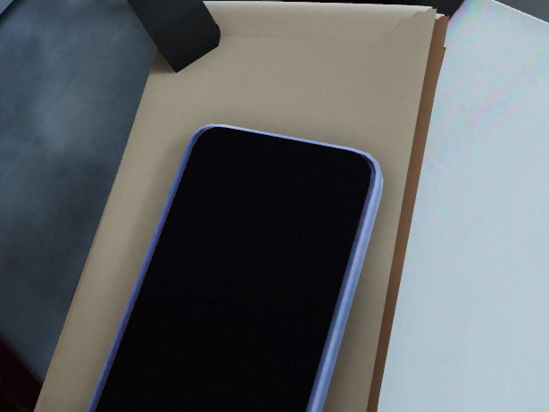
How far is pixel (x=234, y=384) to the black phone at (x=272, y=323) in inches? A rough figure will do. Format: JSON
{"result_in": 1}
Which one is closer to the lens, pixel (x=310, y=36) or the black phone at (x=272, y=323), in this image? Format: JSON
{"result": "black phone at (x=272, y=323)"}
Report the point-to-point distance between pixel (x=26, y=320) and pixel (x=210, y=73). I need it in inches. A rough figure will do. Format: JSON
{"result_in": 13}
